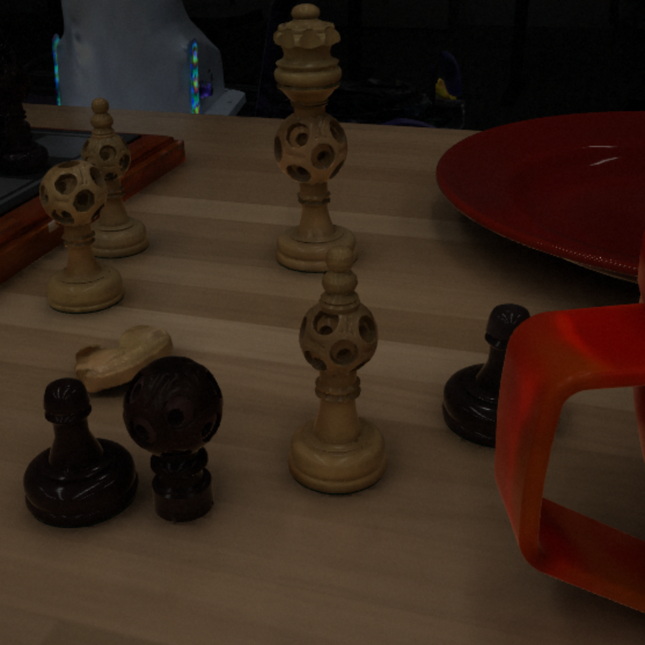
Question: How far into the scene is point (127,16), counting from the camera?
A. 81.3 cm B. 37.1 cm C. 17.0 cm
Answer: A

Question: Which is further into the scene, point (341,182) or point (410,233)?
A. point (341,182) B. point (410,233)
Answer: A

Question: How far does point (145,374) lie from the point of view of this shot?
A. 32.7 cm B. 22.1 cm C. 48.4 cm D. 71.6 cm
Answer: B

Question: Find the depth of point (189,139).
A. 58.4 cm B. 91.9 cm
Answer: A

Question: Is point (28,261) less than 30 cm away from where the picture was taken?
A. No B. Yes
Answer: A

Question: In three-dimensional space, how far apart are point (210,351) and point (145,374)?
A. 20.1 cm B. 10.2 cm C. 5.2 cm D. 39.4 cm
Answer: B

